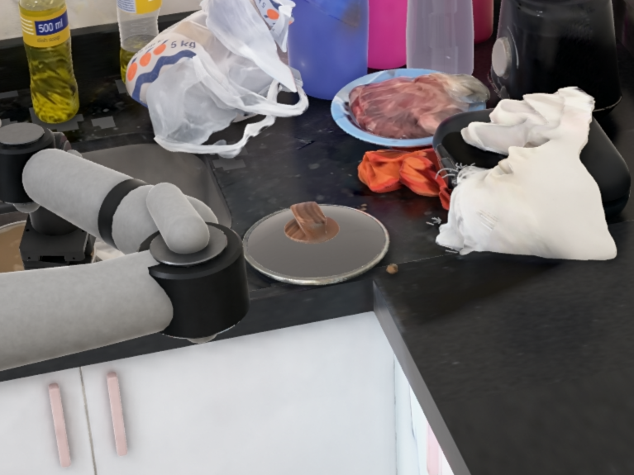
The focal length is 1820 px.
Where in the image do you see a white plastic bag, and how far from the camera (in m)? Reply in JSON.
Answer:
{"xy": [235, 73], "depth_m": 2.439}

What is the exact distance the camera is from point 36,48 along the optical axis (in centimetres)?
245.2

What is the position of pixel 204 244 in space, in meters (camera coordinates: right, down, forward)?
(-0.091, 0.006, 1.464)

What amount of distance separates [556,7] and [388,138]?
0.910 feet

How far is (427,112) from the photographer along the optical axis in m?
2.41

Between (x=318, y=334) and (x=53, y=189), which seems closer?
(x=53, y=189)

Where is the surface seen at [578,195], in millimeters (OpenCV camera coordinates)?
(313, -51, 2174)

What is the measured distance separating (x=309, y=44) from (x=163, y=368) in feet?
1.79

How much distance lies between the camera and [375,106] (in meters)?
2.42

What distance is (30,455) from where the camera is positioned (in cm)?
221.8

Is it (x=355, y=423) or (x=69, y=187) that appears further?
(x=355, y=423)

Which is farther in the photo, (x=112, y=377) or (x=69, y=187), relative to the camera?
(x=112, y=377)

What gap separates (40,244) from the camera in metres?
1.81

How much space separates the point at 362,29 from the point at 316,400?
533 mm

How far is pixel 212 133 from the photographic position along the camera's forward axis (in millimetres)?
2418

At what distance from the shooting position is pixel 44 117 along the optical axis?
251.5cm

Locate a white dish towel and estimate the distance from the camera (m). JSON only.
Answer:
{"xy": [522, 218], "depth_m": 2.189}

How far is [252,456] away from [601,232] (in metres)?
0.53

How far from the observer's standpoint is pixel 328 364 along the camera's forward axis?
2259 millimetres
